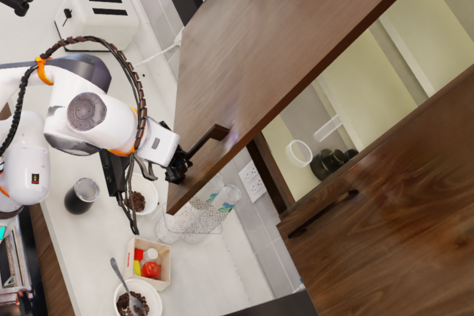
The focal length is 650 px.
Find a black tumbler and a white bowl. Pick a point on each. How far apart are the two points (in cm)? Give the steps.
Black tumbler: at (71, 198), depth ≈ 194.6 cm
White bowl: at (151, 301), depth ≈ 194.6 cm
Offset in the image plane ≈ 39.0 cm
Depth offset = 194.6 − 194.6 = 0.0 cm
Total distance = √(offset in the image plane² + depth offset²) = √(39.0² + 0.0²) = 39.0 cm
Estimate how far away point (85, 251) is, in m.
1.957
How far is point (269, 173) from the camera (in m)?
1.630
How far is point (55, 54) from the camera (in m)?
2.350
